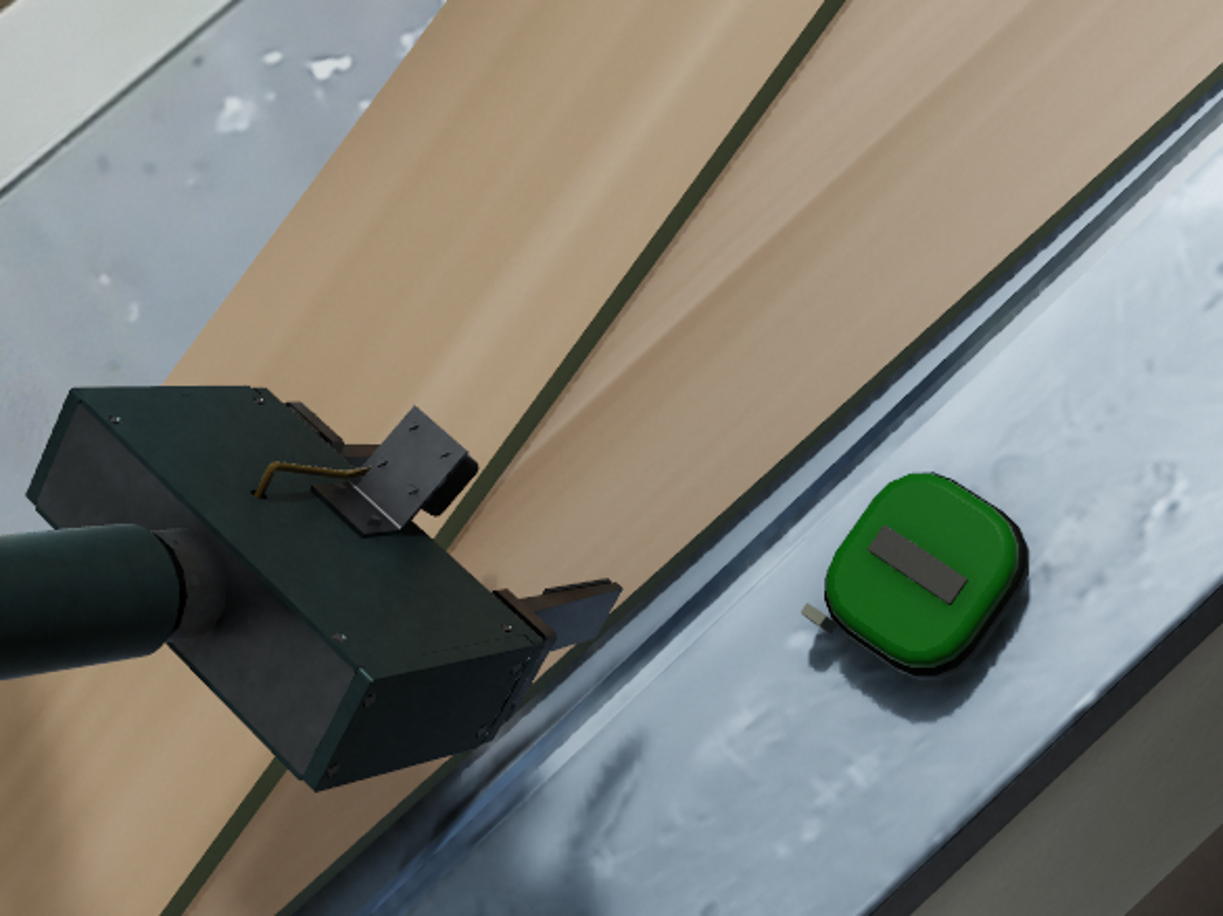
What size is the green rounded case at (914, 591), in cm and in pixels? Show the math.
Physical size ≈ 7.2 cm
Opposite edges: (874, 653), (978, 496)
Apparent size = sqrt((978 - 874)^2 + (653 - 496)^2) = 188 px
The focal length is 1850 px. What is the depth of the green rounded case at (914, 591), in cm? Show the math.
Depth = focal length * physical size / apparent size = 1850 * 7.2 / 188 = 70.9 cm
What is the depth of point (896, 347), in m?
0.761
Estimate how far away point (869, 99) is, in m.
0.793
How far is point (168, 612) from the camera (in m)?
0.539
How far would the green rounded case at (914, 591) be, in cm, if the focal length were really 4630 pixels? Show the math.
Depth = focal length * physical size / apparent size = 4630 * 7.2 / 188 = 177.3 cm
